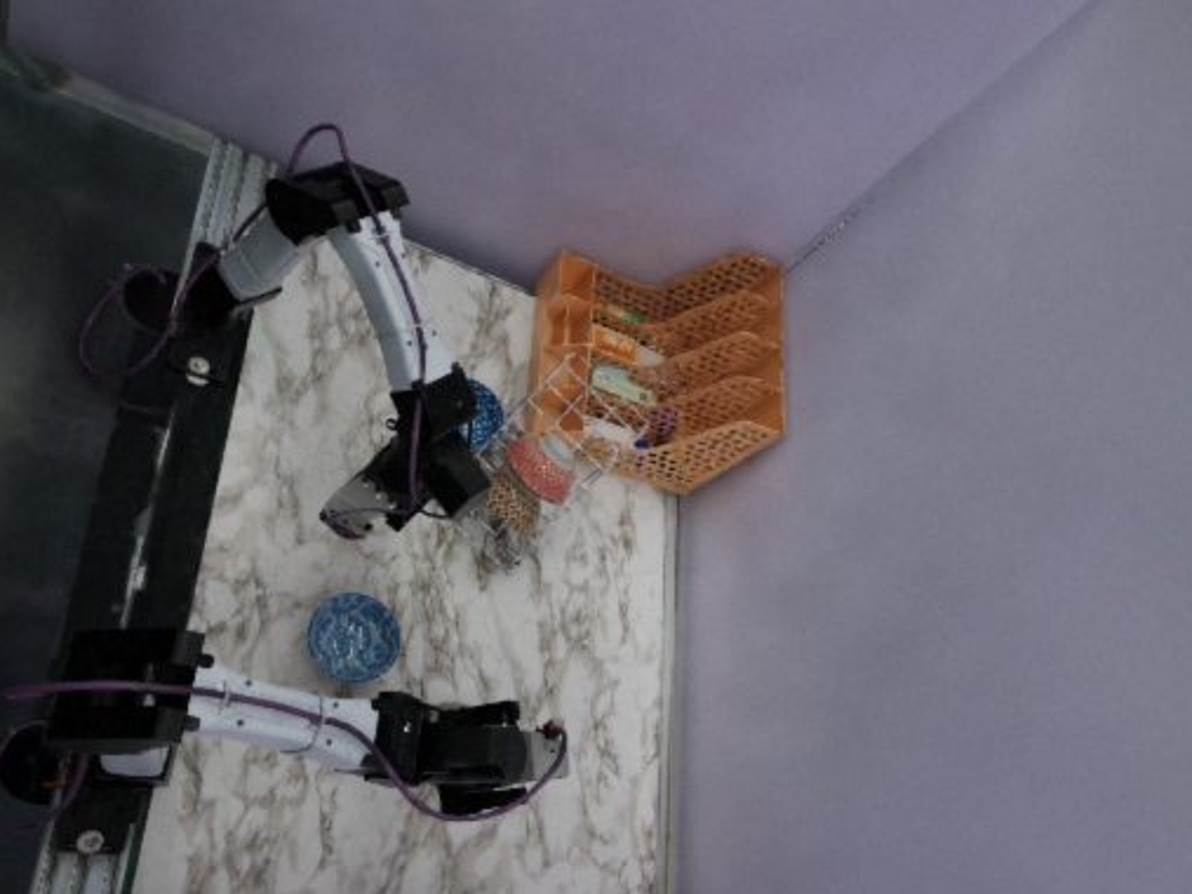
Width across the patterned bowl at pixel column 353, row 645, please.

Around 0.11 m, I'd say.

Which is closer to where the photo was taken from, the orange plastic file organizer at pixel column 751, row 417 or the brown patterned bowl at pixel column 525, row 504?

The brown patterned bowl is the nearer one.

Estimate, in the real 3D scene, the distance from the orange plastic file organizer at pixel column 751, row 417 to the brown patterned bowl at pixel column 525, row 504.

Close to 0.44 m.

